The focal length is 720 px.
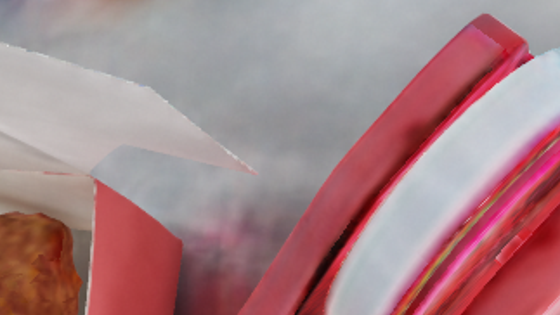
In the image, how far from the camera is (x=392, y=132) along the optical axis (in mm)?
151

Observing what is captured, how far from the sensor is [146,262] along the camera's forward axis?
8.70 inches

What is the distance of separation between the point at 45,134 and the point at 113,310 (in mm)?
60

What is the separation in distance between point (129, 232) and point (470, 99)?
107 millimetres

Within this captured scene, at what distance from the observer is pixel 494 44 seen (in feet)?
0.489

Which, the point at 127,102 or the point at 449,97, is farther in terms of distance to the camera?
the point at 449,97

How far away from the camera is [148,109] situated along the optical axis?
127mm

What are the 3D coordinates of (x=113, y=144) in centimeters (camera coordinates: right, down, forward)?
(-3.7, -0.3, 16.1)

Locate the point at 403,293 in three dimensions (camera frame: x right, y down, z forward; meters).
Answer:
(0.021, 0.023, 0.123)

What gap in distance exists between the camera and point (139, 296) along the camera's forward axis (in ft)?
0.710

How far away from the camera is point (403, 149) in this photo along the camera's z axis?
0.492ft

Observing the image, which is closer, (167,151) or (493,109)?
(493,109)

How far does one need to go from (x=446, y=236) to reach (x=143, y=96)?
5.5 cm

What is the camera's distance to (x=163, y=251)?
0.236 metres

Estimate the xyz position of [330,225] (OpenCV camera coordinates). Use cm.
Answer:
(1.1, 1.5, 15.9)

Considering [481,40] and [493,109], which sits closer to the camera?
[493,109]

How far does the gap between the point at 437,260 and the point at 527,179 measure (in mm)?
21

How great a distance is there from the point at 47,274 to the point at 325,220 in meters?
0.116

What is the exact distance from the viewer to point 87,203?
22.7 centimetres

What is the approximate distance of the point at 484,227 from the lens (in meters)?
0.122

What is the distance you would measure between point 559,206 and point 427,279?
1.25 inches
